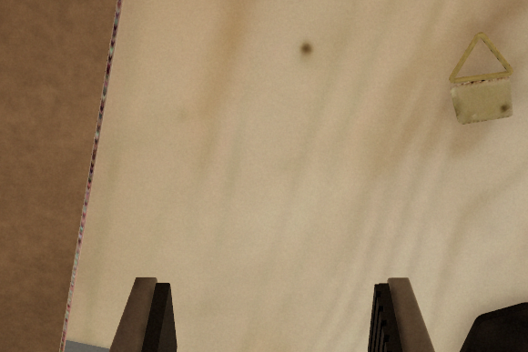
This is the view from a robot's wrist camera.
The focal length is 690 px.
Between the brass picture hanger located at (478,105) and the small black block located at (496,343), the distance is 0.097 m.
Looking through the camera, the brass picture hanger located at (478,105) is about 0.200 m away.
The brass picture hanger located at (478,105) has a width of 0.018 m.
